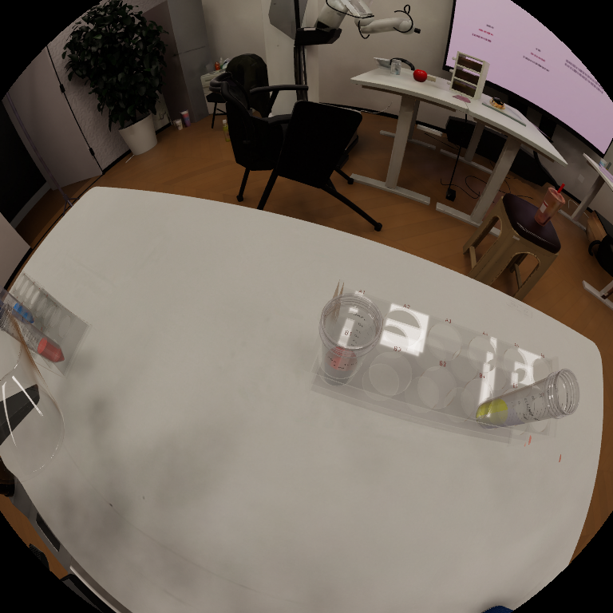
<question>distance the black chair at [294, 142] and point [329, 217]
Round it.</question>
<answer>Straight line: 62 centimeters.</answer>
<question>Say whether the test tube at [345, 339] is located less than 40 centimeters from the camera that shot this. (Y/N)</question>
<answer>Y</answer>
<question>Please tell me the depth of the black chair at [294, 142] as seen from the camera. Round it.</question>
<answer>Roughly 70 centimeters from the viewpoint.</answer>
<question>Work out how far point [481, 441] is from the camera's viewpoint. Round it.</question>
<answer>It's 18 centimeters away.</answer>
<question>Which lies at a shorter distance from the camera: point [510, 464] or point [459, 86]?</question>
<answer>Point [510, 464], I think.</answer>
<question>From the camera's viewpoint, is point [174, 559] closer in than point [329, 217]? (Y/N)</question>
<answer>Y</answer>
